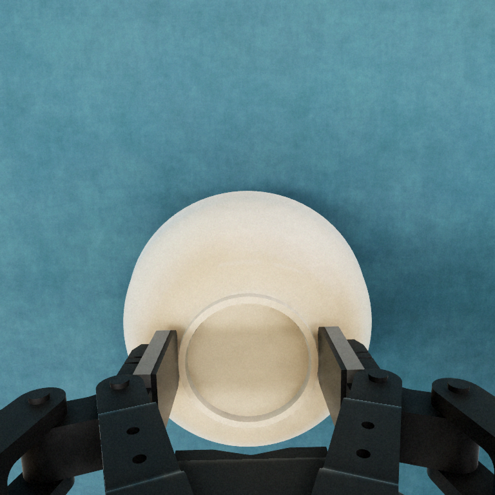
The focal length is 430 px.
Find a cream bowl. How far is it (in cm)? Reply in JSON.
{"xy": [212, 287], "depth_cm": 15.7}
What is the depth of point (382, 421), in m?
0.086
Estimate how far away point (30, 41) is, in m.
0.230
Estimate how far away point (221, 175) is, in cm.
24.4
